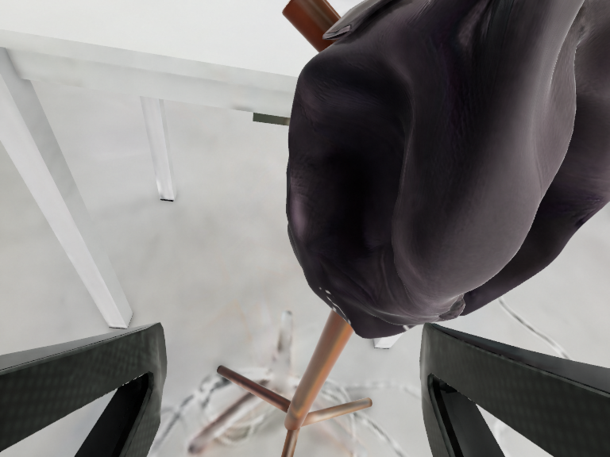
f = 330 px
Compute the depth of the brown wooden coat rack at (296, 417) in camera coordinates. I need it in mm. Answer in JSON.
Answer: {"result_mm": 585}
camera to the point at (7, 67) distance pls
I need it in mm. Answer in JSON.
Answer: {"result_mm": 406}
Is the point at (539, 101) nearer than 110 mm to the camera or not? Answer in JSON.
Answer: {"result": true}
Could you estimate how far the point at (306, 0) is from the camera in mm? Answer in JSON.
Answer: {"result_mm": 149}
